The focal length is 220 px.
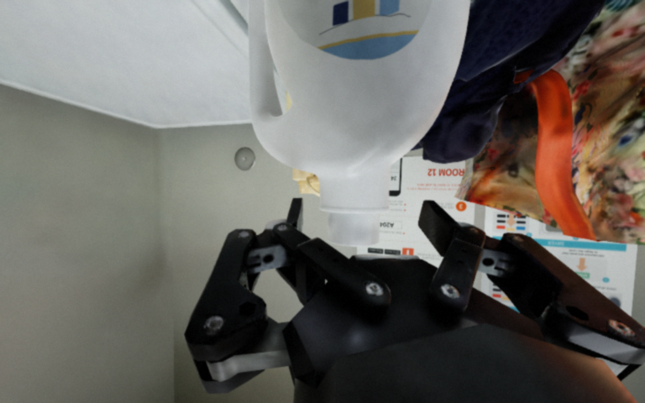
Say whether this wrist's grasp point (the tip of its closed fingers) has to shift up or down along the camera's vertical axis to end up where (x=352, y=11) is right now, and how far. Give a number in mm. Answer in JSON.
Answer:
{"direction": "up", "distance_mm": 120}

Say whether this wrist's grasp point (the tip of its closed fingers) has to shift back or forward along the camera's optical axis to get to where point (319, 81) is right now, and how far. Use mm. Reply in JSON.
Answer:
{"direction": "back", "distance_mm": 23}

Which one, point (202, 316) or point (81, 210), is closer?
point (202, 316)

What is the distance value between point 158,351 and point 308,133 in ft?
4.67

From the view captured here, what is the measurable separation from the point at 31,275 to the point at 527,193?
1.25 metres

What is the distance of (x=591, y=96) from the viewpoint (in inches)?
8.97

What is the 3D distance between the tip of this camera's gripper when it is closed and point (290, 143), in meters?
0.07

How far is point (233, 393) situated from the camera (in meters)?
1.07

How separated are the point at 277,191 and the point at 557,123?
860 millimetres

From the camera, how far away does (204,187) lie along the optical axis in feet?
3.50

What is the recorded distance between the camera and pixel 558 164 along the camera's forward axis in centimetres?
23.7

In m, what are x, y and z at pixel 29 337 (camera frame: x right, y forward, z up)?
(-0.884, 0.672, -0.412)

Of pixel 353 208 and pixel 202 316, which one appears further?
pixel 353 208

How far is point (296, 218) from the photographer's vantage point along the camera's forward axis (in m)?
0.13

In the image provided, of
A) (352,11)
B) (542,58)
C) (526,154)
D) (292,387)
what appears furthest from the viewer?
(292,387)

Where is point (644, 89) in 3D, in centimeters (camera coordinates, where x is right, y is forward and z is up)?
(27.3, 18.8, 9.5)

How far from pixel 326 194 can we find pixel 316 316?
0.12 metres

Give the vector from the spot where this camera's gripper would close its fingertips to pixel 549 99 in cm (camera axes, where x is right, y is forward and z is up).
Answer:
(20.9, 5.9, 10.8)

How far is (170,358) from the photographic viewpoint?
1135mm

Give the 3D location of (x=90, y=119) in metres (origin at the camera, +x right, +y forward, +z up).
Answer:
(-0.830, 0.795, 0.293)

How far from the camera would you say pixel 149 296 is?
102.1 centimetres

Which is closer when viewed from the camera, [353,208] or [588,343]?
[588,343]

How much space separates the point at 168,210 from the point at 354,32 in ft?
4.10

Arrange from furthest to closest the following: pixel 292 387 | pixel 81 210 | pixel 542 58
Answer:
1. pixel 292 387
2. pixel 81 210
3. pixel 542 58

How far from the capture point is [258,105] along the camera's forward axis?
0.20m

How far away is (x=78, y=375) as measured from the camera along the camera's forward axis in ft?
2.58

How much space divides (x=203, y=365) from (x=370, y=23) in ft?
0.61
